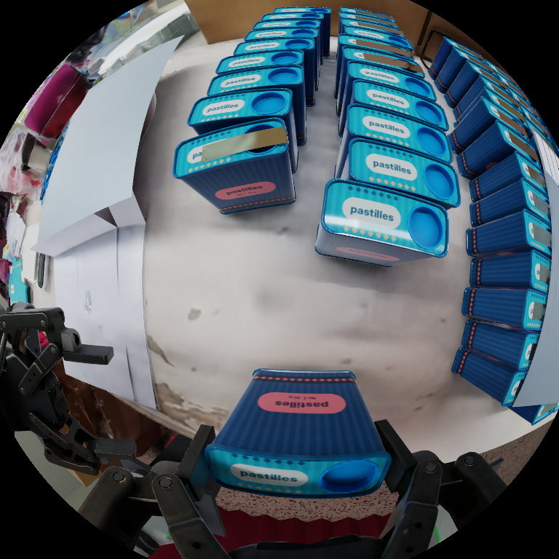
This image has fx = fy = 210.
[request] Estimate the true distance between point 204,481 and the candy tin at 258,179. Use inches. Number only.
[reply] 7.4
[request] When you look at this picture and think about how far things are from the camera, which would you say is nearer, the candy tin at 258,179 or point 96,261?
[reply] candy tin at 258,179
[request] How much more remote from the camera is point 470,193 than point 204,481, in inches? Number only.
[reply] 4.6
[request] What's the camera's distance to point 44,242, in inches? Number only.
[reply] 7.9
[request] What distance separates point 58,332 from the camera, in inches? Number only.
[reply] 3.3
